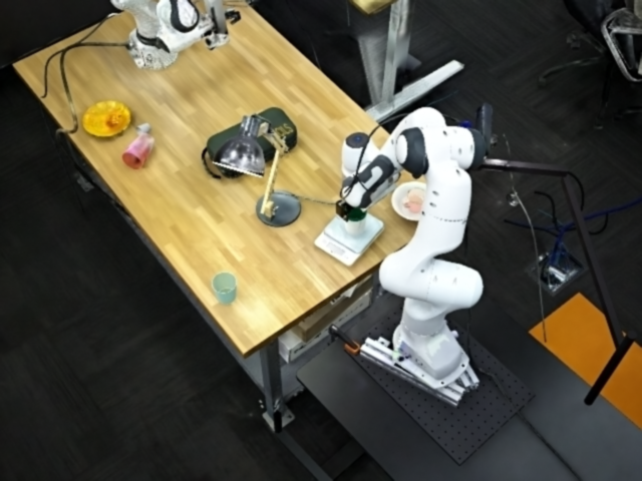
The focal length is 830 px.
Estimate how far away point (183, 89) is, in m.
3.085
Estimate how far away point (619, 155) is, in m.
3.832
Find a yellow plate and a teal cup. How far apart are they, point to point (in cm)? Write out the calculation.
Yellow plate: at (96, 124), depth ≈ 298.0 cm
Teal cup: at (228, 291), depth ≈ 259.3 cm
Offset in the image plane ≈ 77.0 cm
Depth offset = 298.0 − 259.3 = 38.7 cm
Distance = √(offset in the image plane² + depth offset²) = √(77.0² + 38.7²) = 86.2 cm
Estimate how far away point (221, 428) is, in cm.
309.9
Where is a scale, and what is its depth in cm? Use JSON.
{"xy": [338, 245], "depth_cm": 267.0}
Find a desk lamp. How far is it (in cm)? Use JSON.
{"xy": [276, 208], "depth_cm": 269.1}
